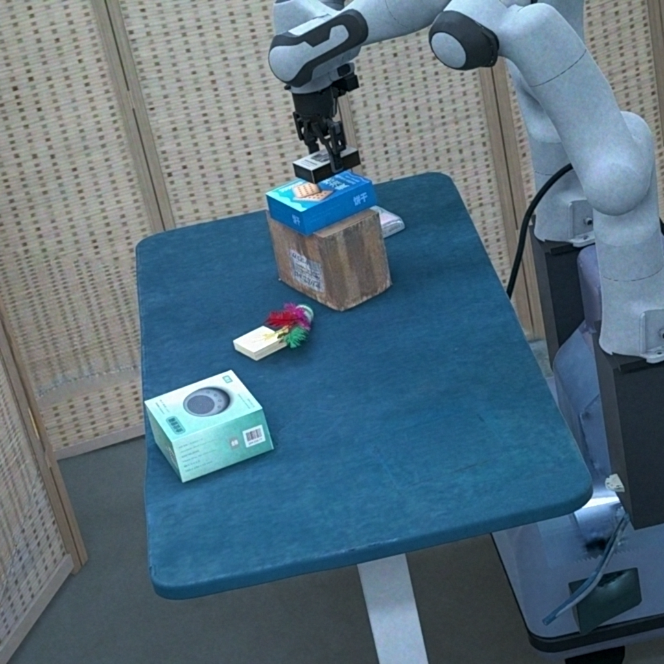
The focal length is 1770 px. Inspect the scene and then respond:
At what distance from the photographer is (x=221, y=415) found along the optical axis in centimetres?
295.2

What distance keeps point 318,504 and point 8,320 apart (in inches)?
49.98

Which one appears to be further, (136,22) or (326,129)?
(136,22)

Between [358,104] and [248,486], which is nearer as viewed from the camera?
[248,486]

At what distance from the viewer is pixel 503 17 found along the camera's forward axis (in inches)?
111.47

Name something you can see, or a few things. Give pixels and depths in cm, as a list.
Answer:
- feather shuttlecock [298,317]: 333.1 cm
- cardboard box [347,258]: 336.4 cm
- blue cookie box [351,194]: 337.4 cm

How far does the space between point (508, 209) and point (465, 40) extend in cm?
171.8

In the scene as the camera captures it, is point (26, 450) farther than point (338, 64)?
Yes

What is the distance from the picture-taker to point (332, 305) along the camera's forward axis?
11.167 ft

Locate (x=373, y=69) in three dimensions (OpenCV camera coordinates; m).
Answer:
(0.101, -0.633, 4.257)

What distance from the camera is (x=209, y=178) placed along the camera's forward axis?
14.215ft

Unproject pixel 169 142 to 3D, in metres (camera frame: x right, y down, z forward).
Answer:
(-0.393, -0.459, 4.285)

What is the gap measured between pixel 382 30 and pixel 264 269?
788 millimetres

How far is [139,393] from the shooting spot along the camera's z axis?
14.923ft

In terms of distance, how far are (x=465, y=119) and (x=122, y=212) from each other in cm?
87.6

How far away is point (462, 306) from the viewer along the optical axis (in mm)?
3316

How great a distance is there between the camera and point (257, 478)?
2.91 metres

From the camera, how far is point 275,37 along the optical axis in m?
3.12
